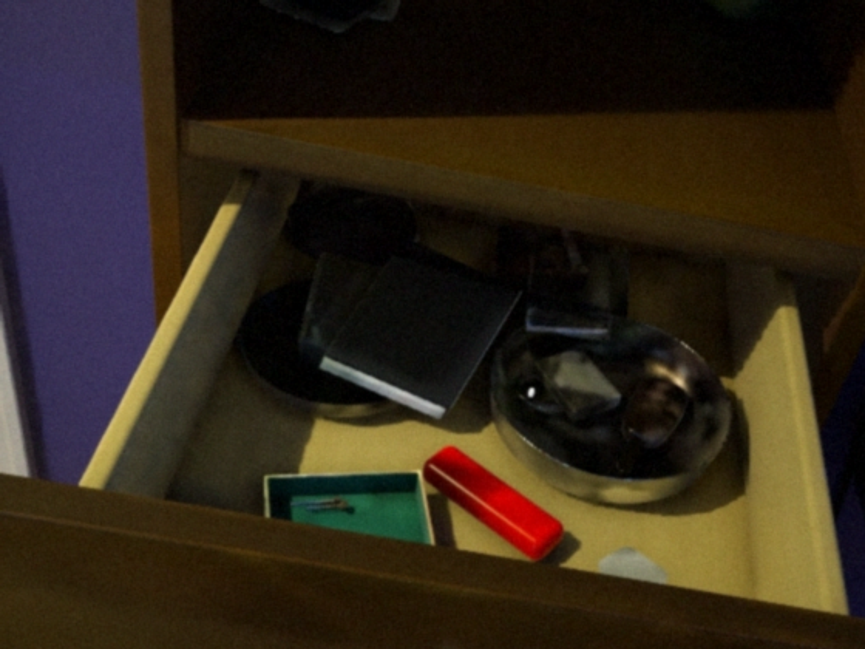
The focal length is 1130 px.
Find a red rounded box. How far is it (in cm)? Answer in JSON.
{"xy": [501, 510], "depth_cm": 52.5}
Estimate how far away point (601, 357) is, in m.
0.637
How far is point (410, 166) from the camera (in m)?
0.538
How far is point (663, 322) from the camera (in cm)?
67.7
